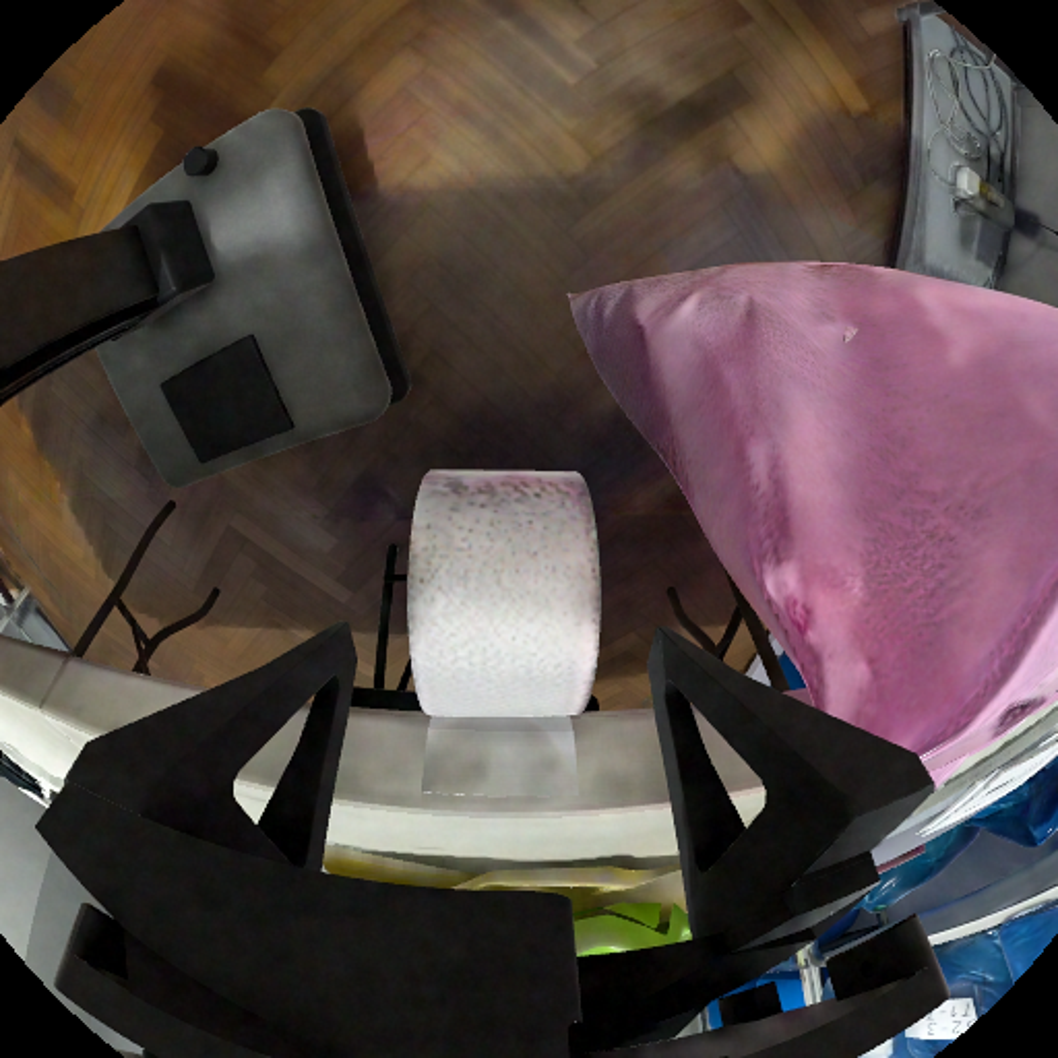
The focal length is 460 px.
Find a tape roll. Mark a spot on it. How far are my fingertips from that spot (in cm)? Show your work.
Where the fingertips would meet: at (501, 646), depth: about 11.6 cm
Tape roll: at (534, 658), depth: about 11.4 cm
Forward = object depth - fingertip depth = 11.4 - 11.6 = -0.2 cm
Right of the fingertips: about 0.8 cm
Down from the fingertips: about 0.3 cm
Straight-line distance = sqrt(forward^2 + right^2 + down^2) = sqrt((-0.2)^2 + 0.8^2 + 0.3^2) = 0.9 cm
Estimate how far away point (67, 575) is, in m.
1.03
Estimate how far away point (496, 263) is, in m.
0.63
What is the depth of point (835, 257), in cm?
58.7
